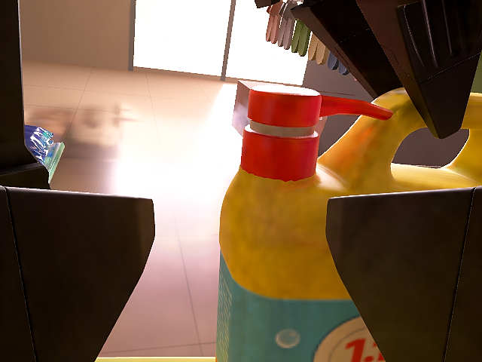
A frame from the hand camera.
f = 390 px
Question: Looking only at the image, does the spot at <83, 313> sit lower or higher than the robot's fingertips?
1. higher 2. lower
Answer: 2

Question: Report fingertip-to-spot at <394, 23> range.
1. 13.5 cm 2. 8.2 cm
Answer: 2

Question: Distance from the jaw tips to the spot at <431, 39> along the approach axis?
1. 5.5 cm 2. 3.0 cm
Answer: 1

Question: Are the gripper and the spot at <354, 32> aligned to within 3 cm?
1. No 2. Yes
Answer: 1

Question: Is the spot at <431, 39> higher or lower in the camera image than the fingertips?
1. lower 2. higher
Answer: 2

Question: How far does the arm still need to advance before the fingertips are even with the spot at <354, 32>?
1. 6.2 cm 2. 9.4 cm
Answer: 2

